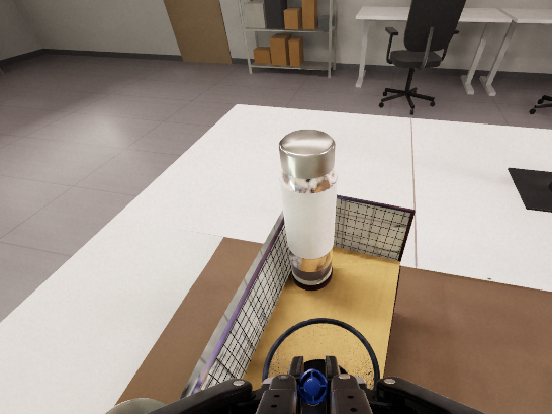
### Does the end effector need a leftward or rightward shift to align with the black mesh pen holder near 345,325?
[A] left [B] right
[B]

### What's the distance to the cylindrical container near 314,213 from the camera position?
[A] 26 cm [B] 13 cm
[A]

### For this frame, decide whether the end effector is aligned with the cylindrical container near 314,213 to within 5 cm.
[A] No [B] Yes
[A]

